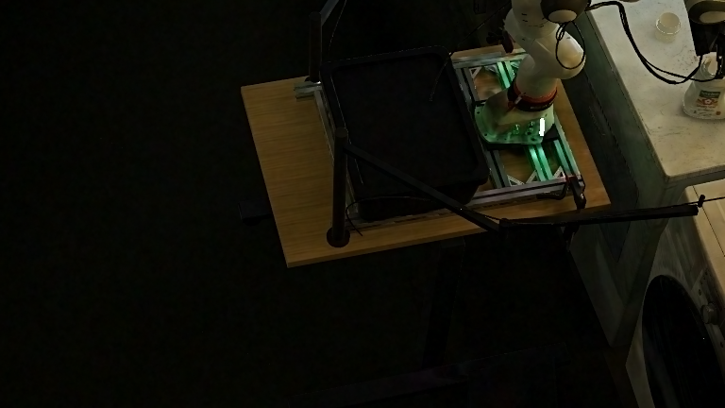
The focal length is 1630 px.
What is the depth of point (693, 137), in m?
4.443
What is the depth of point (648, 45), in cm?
462.5
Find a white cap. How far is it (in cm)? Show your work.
Pixel: (668, 20)
Opposite edges: (668, 12), (668, 42)
Apparent span = 42 - 12 = 30 px
Real span ~ 8.5 cm
Distance = focal length * real span / apparent span = 1630 * 8.5 / 30 = 461.8 cm
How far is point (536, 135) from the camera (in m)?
4.544
